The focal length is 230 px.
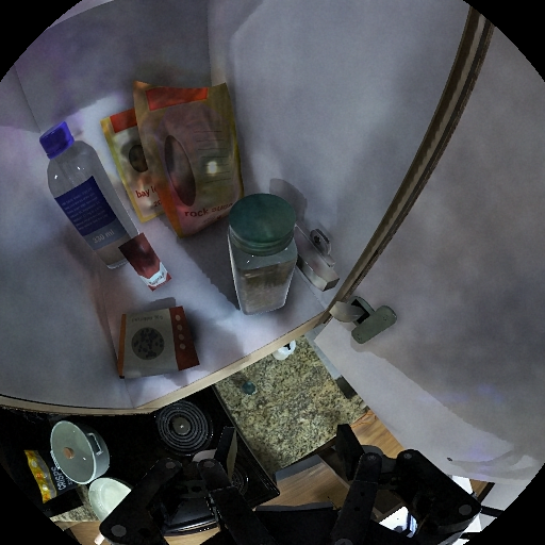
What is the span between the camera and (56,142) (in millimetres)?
107

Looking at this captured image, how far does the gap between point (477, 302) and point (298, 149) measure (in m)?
0.15

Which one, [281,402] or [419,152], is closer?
[419,152]

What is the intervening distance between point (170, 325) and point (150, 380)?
0.06m

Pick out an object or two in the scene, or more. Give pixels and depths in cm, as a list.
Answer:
- jar (267, 221): 13.7 cm
- pot lid (72, 439): 42.3 cm

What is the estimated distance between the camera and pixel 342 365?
244 millimetres

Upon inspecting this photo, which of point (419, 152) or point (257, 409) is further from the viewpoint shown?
point (257, 409)

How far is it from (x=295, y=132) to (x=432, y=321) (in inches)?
6.00

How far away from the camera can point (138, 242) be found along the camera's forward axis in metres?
0.19

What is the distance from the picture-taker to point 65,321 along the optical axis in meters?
0.13

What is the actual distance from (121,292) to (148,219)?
114 mm

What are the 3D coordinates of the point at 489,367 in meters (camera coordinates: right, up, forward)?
(0.115, -0.051, 0.075)

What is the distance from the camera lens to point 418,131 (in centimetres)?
6.9

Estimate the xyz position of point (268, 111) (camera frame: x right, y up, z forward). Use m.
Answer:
(-0.003, 0.132, 0.155)

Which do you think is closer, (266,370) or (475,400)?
(475,400)

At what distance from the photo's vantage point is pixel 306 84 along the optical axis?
0.352ft

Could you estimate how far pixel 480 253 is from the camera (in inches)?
2.57

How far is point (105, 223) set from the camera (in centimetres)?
18.9
